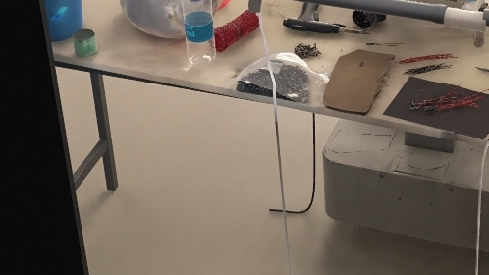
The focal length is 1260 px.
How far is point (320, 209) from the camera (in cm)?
340.8
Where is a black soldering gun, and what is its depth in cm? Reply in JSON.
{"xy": [312, 22], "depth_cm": 279.8}
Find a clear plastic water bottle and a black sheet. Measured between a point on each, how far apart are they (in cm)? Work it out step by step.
Clear plastic water bottle: pixel (197, 55), depth ≈ 272.2 cm
Black sheet: pixel (465, 116), depth ≈ 247.2 cm
Offset in the image plane ≈ 52.2 cm
Depth offset = 272.2 - 247.2 = 25.0 cm
Straight-line distance = √(offset in the image plane² + depth offset²) = √(52.2² + 25.0²) = 57.9 cm
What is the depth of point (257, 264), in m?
3.249
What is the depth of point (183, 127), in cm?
380.9
